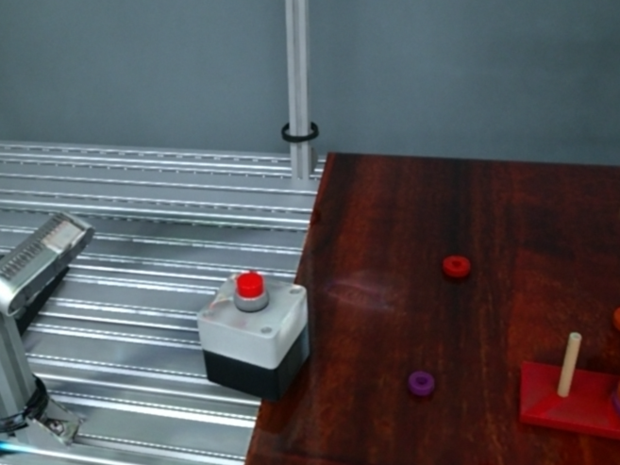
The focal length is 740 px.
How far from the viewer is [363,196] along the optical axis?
2.859ft

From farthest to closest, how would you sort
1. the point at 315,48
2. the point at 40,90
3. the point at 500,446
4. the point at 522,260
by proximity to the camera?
the point at 40,90 > the point at 315,48 > the point at 522,260 > the point at 500,446

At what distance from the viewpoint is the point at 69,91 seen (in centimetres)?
99.2

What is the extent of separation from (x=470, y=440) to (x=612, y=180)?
0.45 meters

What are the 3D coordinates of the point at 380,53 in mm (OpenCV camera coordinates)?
(84, -214, 899)

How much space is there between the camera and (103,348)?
66.2 centimetres

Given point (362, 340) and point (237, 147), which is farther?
point (237, 147)

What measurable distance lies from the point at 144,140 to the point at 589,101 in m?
0.57

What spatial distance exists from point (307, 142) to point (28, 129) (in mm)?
431

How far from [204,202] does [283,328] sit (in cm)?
33.1

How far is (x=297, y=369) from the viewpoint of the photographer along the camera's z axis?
628 mm

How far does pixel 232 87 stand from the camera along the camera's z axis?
37.49 inches

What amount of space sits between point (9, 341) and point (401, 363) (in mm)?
320

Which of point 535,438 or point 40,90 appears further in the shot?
point 40,90

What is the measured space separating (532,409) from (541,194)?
1.140 ft

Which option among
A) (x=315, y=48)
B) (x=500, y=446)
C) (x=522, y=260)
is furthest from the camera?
(x=315, y=48)

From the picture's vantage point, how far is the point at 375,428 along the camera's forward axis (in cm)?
57.9

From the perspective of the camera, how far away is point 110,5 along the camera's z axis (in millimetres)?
916

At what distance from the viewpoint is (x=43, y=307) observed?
71.3cm

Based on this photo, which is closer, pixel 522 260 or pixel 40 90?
pixel 522 260

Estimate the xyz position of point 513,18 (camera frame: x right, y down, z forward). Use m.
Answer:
(0.227, -0.240, 0.854)

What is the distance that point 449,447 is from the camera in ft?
1.85

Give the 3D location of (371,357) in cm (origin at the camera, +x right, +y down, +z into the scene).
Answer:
(5.3, 10.8, 64.6)
